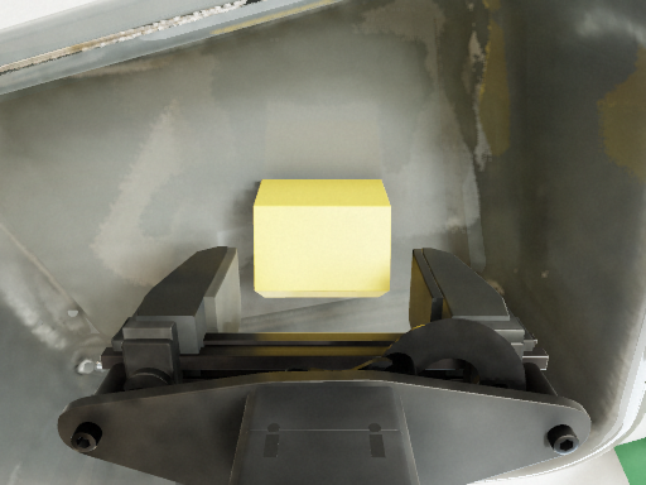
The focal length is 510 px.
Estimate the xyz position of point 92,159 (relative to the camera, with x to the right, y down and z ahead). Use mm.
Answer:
(-76, -27, 168)

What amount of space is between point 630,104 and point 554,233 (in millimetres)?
57

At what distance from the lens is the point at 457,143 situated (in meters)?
0.16

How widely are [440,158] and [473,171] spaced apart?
0.48 inches

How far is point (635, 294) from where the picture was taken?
0.12 meters

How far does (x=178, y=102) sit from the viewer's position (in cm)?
15.5

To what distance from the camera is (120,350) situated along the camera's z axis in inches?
4.47

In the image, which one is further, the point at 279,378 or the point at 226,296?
the point at 226,296

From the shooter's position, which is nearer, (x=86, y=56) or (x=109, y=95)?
(x=86, y=56)

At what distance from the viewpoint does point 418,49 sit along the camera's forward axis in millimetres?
145

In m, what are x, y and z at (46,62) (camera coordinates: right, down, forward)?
(-0.042, -0.027, 0.078)

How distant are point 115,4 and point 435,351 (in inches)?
3.24

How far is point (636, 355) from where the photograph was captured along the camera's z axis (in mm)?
131

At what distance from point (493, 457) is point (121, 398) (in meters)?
0.07

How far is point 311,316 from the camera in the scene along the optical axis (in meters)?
0.22

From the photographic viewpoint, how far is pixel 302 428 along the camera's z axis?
0.271 ft
